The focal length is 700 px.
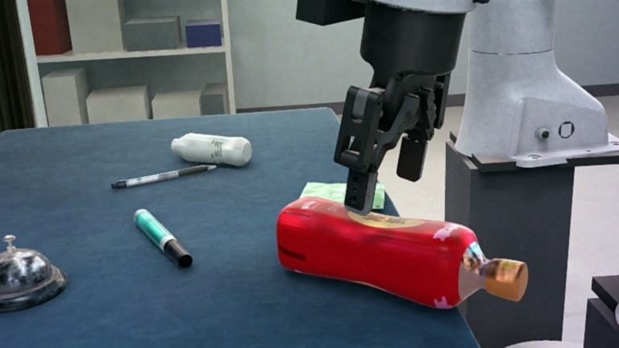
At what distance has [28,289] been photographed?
612 millimetres

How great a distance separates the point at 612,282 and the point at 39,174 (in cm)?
75.2

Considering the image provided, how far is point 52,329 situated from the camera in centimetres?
56.6

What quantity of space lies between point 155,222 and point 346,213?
0.226 meters

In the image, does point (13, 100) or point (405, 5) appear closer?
point (405, 5)

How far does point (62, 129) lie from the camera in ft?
4.053

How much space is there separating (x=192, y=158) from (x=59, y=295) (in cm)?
39.1

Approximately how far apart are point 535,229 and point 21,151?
31.02 inches

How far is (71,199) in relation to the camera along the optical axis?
0.872m

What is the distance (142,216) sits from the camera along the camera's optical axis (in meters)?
0.757

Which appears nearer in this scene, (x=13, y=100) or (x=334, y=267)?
(x=334, y=267)

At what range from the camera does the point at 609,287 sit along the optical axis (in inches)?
22.52

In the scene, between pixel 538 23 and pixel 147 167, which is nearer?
pixel 538 23

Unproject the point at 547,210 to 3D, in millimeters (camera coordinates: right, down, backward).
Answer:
(322, 50, -946)

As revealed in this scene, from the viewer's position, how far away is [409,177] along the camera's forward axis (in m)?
0.621

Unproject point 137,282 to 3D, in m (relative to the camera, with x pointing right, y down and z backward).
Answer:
(-0.158, 0.100, -0.642)

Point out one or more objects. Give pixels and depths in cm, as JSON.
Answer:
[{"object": "silver pen", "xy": [204, 168], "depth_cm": 95.1}, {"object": "white bottle", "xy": [197, 142], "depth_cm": 97.8}, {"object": "red bottle", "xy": [457, 263], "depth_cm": 54.6}, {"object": "dome shaped call bell", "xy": [21, 292], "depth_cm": 60.8}]

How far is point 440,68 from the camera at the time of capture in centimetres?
51.3
